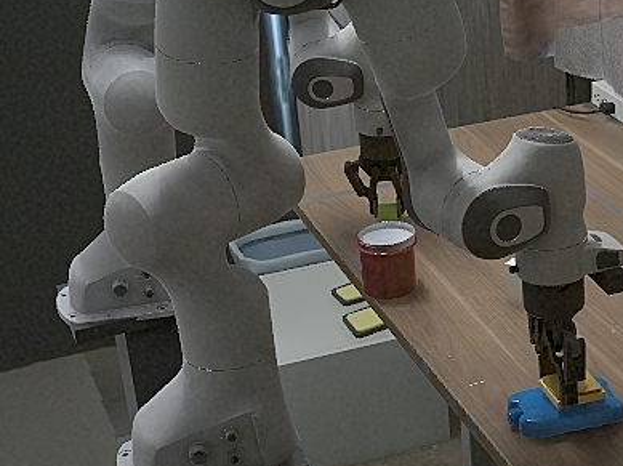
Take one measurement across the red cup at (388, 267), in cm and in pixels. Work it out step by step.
Real span ≈ 8.1 cm
Edge pixels: (362, 269), (416, 266)
Span in the image = √((416 − 362)² + (269 − 266)²) = 54 px
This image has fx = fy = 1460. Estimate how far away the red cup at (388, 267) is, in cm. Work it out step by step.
Depth = focal length × real span / span in the image = 1460 × 8.1 / 54 = 219.0 cm
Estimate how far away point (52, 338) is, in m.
3.92
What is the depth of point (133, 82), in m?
1.97
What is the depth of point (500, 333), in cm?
205.9
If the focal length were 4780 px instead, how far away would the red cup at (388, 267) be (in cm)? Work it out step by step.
Depth = focal length × real span / span in the image = 4780 × 8.1 / 54 = 717.0 cm
